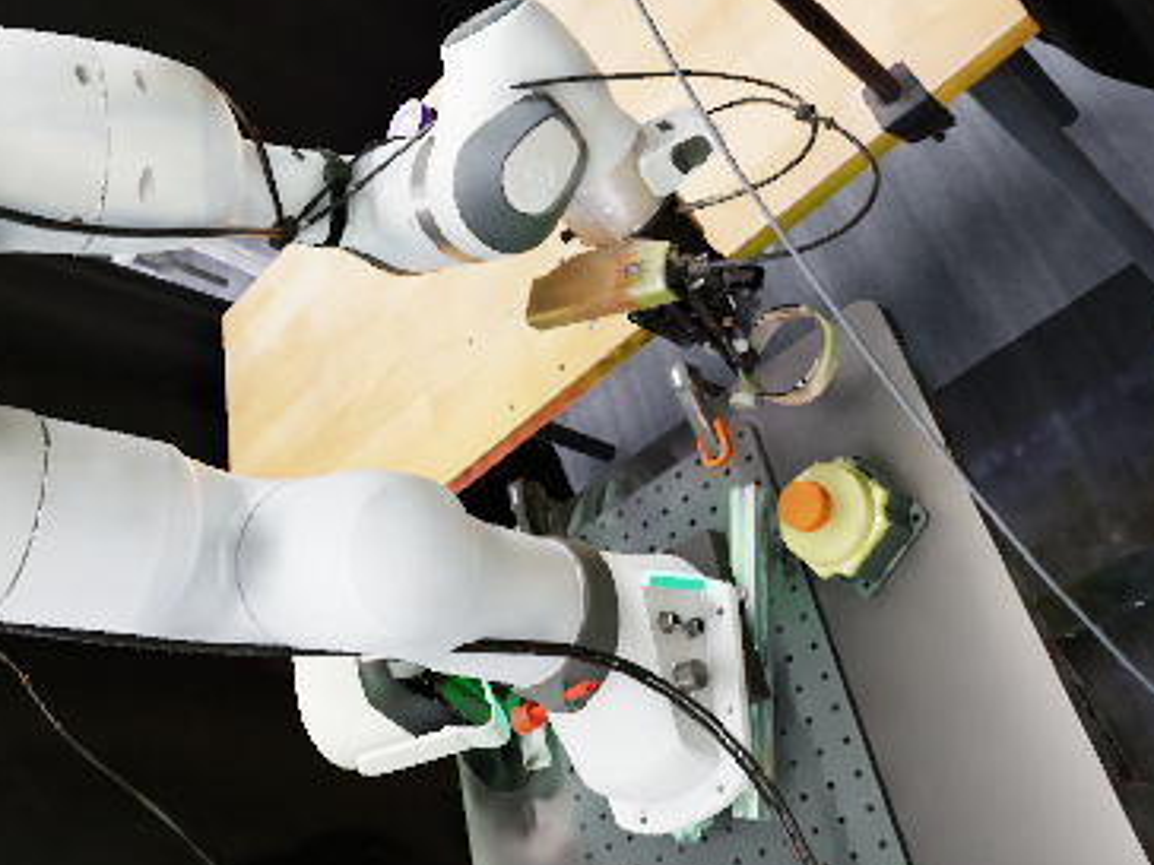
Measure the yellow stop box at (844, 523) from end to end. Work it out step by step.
Actual size ~ 9.2 cm
Endpoints: (810, 566), (884, 474)
Apparent size = sqrt((884 - 810)**2 + (566 - 474)**2) = 118 px
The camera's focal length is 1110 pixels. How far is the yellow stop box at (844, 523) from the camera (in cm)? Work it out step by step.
Depth = focal length * actual size / apparent size = 1110 * 9.2 / 118 = 86.5 cm
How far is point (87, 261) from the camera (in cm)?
180.3
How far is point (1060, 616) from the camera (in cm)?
149.7
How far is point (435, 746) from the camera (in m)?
0.927
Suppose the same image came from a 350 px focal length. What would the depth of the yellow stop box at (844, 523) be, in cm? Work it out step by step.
Depth = focal length * actual size / apparent size = 350 * 9.2 / 118 = 27.3 cm
